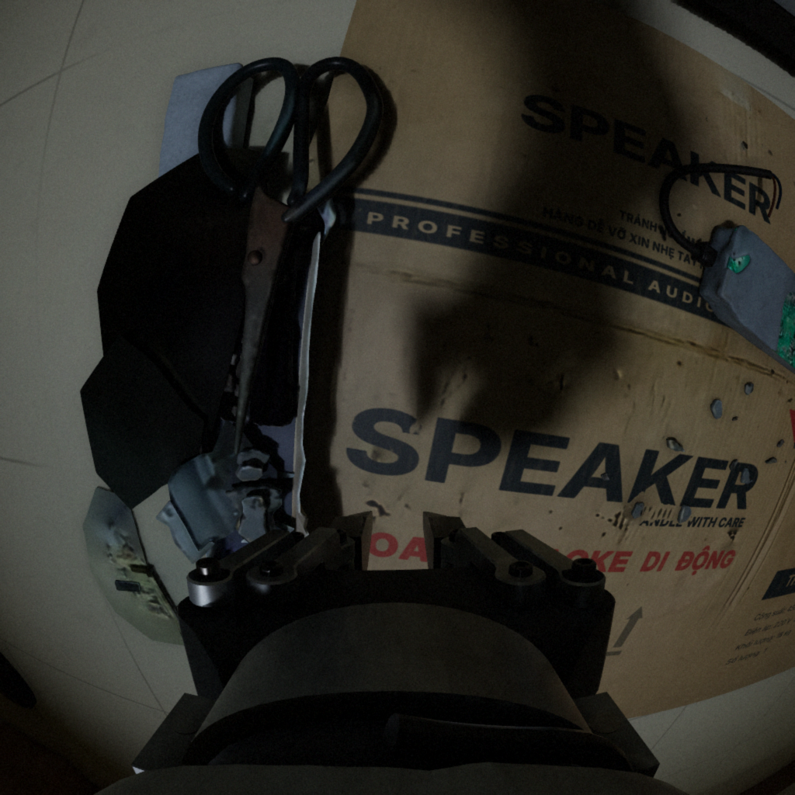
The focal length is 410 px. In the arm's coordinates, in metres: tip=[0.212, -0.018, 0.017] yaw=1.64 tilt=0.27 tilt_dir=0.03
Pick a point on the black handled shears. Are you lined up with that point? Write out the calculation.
Black handled shears: pixel (270, 241)
Going straight down, the gripper lands at: (399, 447)
Error right in the image ~ -0.068 m
Error up in the image ~ 0.133 m
Image right, in the arm's axes = (cos(yaw), sin(yaw)) = (cos(1.64), sin(1.64)) = (-0.069, 0.998)
Image up, in the arm's axes = (-sin(yaw), cos(yaw)) = (-0.998, -0.069)
Move = error right * image right + error up * image up = -0.068 * (-0.069, 0.998) + 0.133 * (-0.998, -0.069) = (-0.128, -0.077) m
Goal = tip + move = (0.212, -0.018) + (-0.128, -0.077) = (0.084, -0.095) m
Length of the move = sqrt((-0.128)**2 + (-0.077)**2) = 0.149 m
Lined up (within 0.02 m)? 0.149 >= 0.02, so no
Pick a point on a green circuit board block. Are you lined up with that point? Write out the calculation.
Green circuit board block: pixel (748, 299)
Going straight down, the gripper lands at: (399, 447)
Error right in the image ~ 0.253 m
Error up in the image ~ 0.119 m
Image right, in the arm's axes = (cos(yaw), sin(yaw)) = (cos(1.64), sin(1.64)) = (-0.069, 0.998)
Image up, in the arm's axes = (-sin(yaw), cos(yaw)) = (-0.998, -0.069)
Move = error right * image right + error up * image up = 0.253 * (-0.069, 0.998) + 0.119 * (-0.998, -0.069) = (-0.136, 0.244) m
Goal = tip + move = (0.212, -0.018) + (-0.136, 0.244) = (0.076, 0.226) m
Length of the move = sqrt((-0.136)**2 + 0.244**2) = 0.279 m
Lined up (within 0.02 m)? 0.279 >= 0.02, so no
